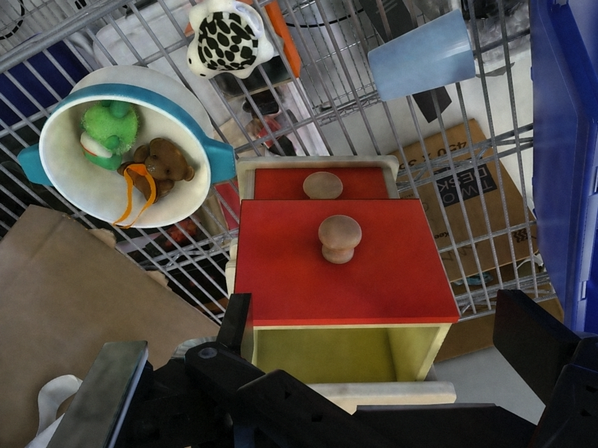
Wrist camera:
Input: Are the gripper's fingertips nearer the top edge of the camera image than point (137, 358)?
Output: yes
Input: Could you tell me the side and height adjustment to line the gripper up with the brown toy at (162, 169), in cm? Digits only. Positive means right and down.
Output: [-13.7, -2.1]
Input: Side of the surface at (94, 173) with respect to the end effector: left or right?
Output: left
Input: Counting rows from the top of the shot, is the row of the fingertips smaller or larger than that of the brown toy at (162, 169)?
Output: larger
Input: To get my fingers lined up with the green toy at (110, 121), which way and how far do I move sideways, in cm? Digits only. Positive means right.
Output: -17.0
